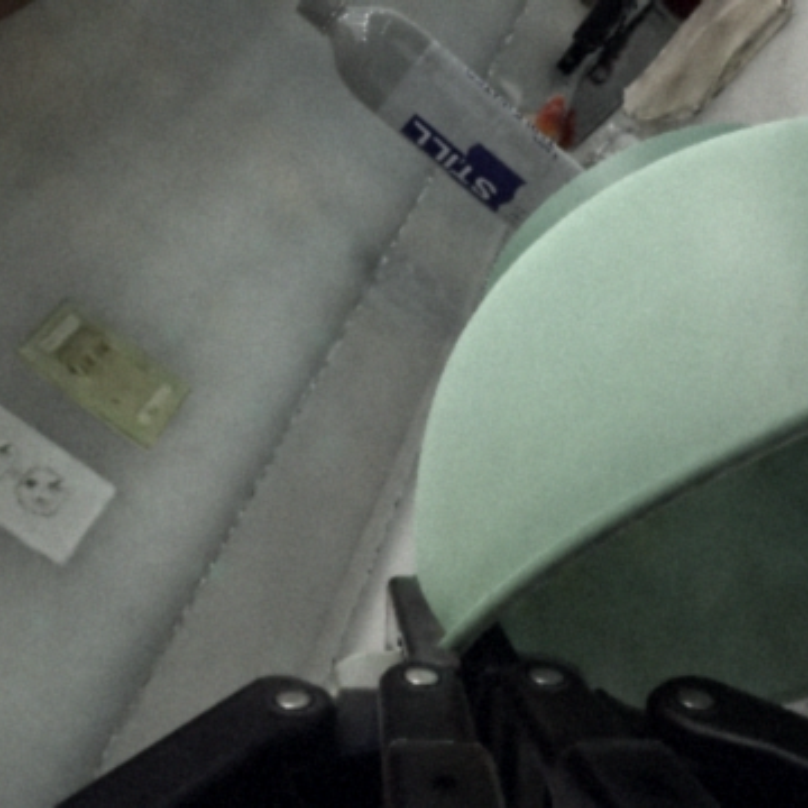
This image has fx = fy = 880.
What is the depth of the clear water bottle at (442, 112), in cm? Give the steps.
Physical size: about 7.2 cm
Endpoints: (413, 147), (475, 75)
Apparent size = sqrt((475 - 413)^2 + (147 - 75)^2) = 95 px
Distance = focal length * physical size / apparent size = 880 * 7.2 / 95 = 66.7 cm
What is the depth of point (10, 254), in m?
0.64
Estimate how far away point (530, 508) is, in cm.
12.4
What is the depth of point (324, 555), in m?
0.63
